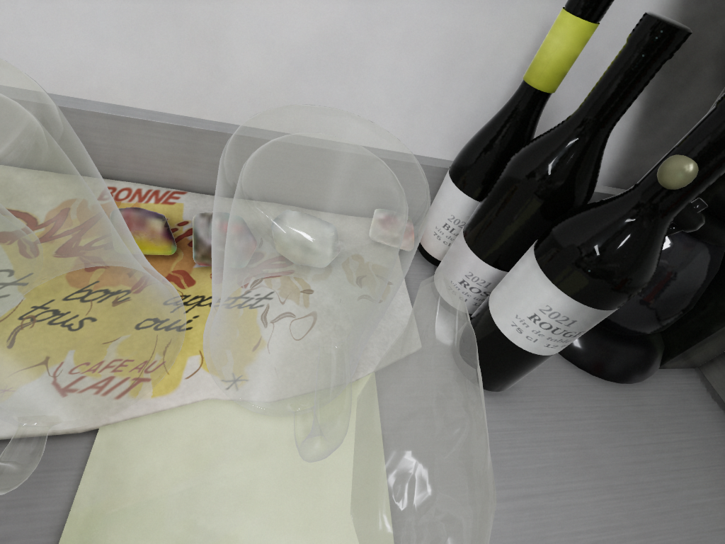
Estimate the distance that separates the wine bottle at 563,275 and the clear container at 289,185.
A: 19.9 cm B: 9.6 cm
-> A
Estimate the distance that separates pixel 602,143 and pixel 189,273.
A: 17.5 cm B: 37.2 cm
-> B
Estimate the distance that separates pixel 500,196 and pixel 398,34.
A: 8.6 cm B: 17.6 cm
-> B
Estimate the distance that separates pixel 170,202 and pixel 76,107.
A: 3.0 cm B: 5.8 cm C: 11.1 cm D: 21.2 cm
-> C
How far is pixel 76,107 from me, looking through this camera?
A: 8.6 cm B: 33.5 cm C: 16.9 cm
-> B
The wine bottle at 563,275 further away than the clear container at 289,185?
A: Yes B: No
-> A
How far back from the lens is pixel 602,143?
A: 27.6 cm B: 19.2 cm
-> A
